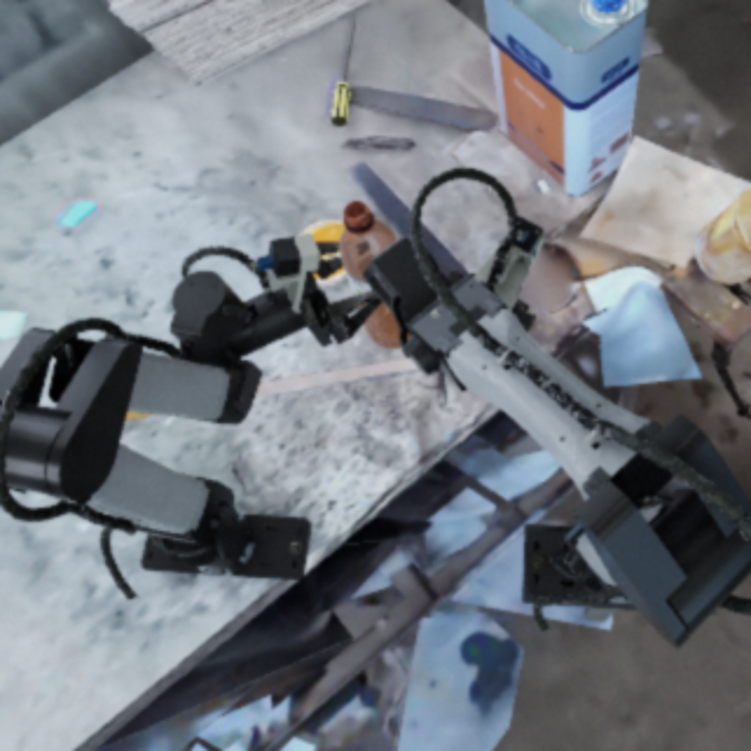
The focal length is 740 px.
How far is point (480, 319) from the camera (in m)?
0.58
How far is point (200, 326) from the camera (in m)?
0.74
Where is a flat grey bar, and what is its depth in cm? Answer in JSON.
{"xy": [398, 101], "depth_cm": 117.8}
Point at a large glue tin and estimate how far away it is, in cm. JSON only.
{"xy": [586, 111], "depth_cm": 88.6}
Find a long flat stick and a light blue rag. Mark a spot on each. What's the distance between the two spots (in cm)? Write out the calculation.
Long flat stick: at (342, 373), depth ≈ 98.1 cm
Light blue rag: at (639, 314), depth ≈ 104.6 cm
Gap across the image ≈ 41.4 cm
Depth gap = 104.6 - 98.1 = 6.5 cm
Distance = sqrt(gap across the image^2 + depth gap^2) = sqrt(41.4^2 + 6.5^2) = 41.9 cm
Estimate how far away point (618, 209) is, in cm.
102.5
